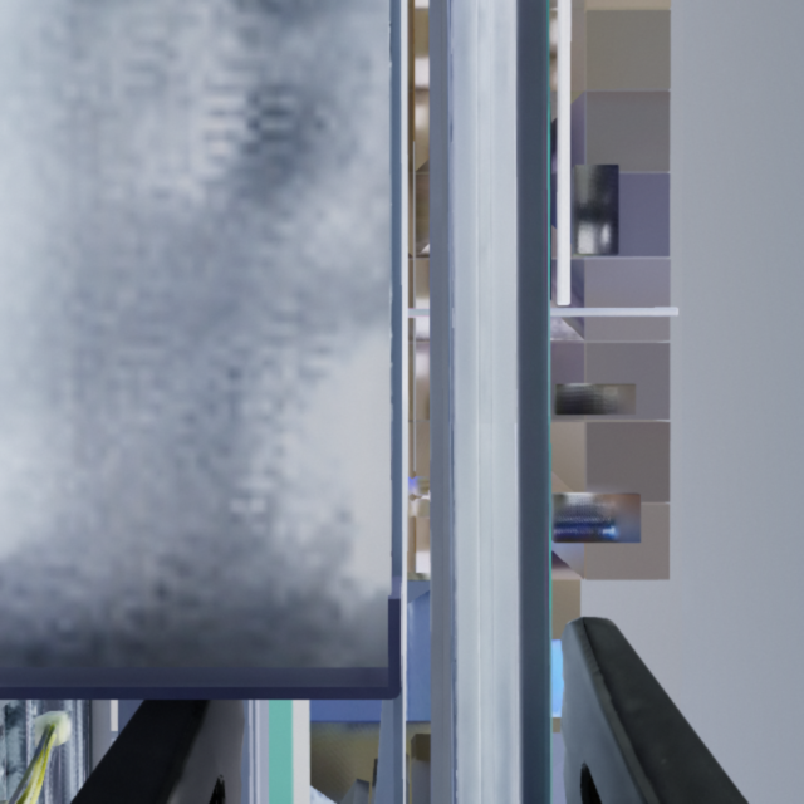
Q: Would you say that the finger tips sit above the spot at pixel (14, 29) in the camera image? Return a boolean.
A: false
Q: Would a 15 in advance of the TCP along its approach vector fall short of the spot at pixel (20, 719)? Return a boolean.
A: false
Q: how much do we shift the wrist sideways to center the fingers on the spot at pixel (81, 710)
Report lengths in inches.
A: 6.2 in to the left
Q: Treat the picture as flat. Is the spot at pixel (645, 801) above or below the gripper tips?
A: below
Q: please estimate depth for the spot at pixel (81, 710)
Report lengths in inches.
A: roughly 17.7 in
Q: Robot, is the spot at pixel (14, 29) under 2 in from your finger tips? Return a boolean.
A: false
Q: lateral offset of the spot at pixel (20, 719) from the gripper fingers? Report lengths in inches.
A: 6.4 in to the left
